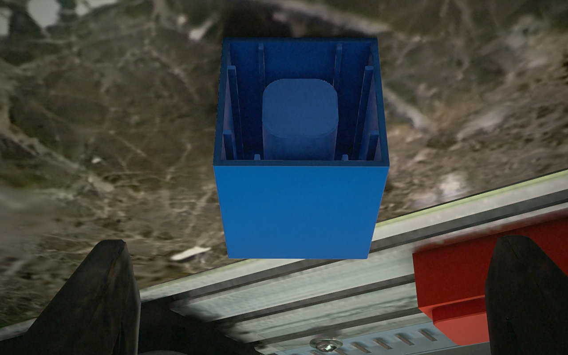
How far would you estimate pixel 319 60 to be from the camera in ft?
0.456

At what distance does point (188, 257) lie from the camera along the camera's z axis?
223 millimetres

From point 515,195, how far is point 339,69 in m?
0.078

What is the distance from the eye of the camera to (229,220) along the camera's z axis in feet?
0.444

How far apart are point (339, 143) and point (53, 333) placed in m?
0.099

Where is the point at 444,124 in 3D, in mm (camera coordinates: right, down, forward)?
(39, -13, 160)

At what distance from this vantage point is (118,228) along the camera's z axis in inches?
8.11

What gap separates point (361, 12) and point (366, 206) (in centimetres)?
3.8

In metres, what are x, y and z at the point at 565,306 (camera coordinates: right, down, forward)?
(0.035, 0.016, 0.083)

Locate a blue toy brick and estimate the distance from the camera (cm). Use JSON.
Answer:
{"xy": [308, 120], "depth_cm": 12.7}

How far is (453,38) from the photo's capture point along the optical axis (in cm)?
13.5

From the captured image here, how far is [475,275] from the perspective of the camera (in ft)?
0.669

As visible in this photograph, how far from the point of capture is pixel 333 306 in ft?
0.850

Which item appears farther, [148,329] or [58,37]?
[148,329]

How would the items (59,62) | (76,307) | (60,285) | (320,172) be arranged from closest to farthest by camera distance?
(76,307), (320,172), (59,62), (60,285)

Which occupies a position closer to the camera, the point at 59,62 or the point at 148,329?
the point at 59,62

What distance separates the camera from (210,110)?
0.156m

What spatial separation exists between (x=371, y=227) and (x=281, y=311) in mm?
139
